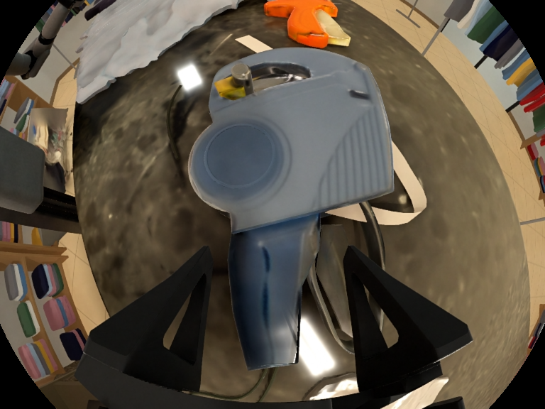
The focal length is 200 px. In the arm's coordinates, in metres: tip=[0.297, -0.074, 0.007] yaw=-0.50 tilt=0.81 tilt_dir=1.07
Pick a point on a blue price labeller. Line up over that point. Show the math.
Blue price labeller: pixel (277, 111)
Going straight down, the gripper lands at: (278, 254)
Error right in the picture ≈ 0.000 m
Error up in the picture ≈ 0.088 m
Picture right, in the arm's axes = (cos(yaw), sin(yaw)) = (cos(-0.50), sin(-0.50)) = (0.878, -0.479)
Picture up, in the arm's axes = (-sin(yaw), cos(yaw)) = (0.479, 0.878)
Move = error right * picture right + error up * picture up = 0.000 * (0.878, -0.479) + 0.088 * (0.479, 0.878) = (0.042, 0.077) m
New position = tip + move = (0.297, -0.074) + (0.042, 0.077) = (0.339, 0.003) m
Length of the move = sqrt(0.042^2 + 0.077^2) = 0.088 m
Lined up already (within 0.02 m)? 0.088 >= 0.02, so no
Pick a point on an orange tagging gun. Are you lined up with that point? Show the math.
Orange tagging gun: pixel (307, 15)
Going straight down, the gripper lands at: (278, 254)
Error right in the picture ≈ 0.042 m
Error up in the picture ≈ 0.277 m
Picture right, in the arm's axes = (cos(yaw), sin(yaw)) = (cos(-0.50), sin(-0.50)) = (0.878, -0.479)
Picture up, in the arm's axes = (-sin(yaw), cos(yaw)) = (0.479, 0.878)
Move = error right * picture right + error up * picture up = 0.042 * (0.878, -0.479) + 0.277 * (0.479, 0.878) = (0.170, 0.223) m
New position = tip + move = (0.297, -0.074) + (0.170, 0.223) = (0.467, 0.149) m
Length of the move = sqrt(0.170^2 + 0.223^2) = 0.280 m
Lined up (within 0.02 m)? 0.280 >= 0.02, so no
